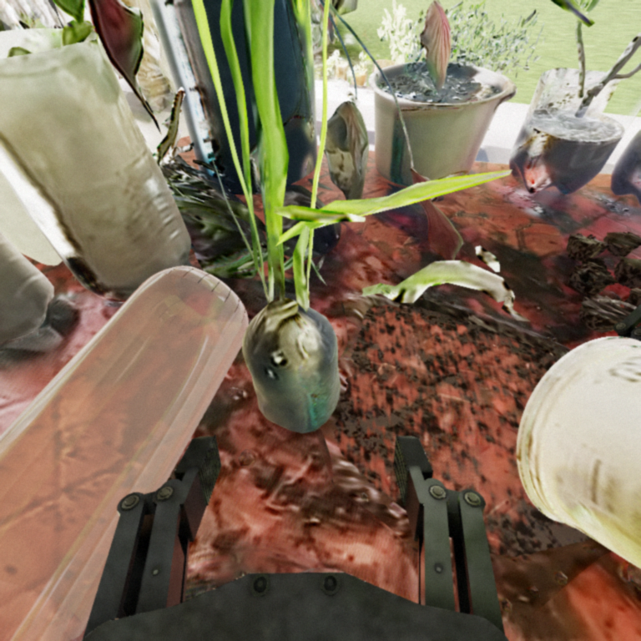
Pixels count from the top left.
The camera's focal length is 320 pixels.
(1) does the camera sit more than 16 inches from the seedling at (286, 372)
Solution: no
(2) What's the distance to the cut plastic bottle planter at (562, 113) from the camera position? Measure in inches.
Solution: Somewhere near 14 inches.
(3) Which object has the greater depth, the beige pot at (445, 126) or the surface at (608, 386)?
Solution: The beige pot at (445, 126) is farther.
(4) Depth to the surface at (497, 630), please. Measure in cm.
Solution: That's 7 centimeters.
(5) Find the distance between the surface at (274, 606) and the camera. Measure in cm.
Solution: It's 7 centimeters away.
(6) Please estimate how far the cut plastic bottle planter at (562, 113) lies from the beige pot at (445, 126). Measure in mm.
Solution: 123 millimeters
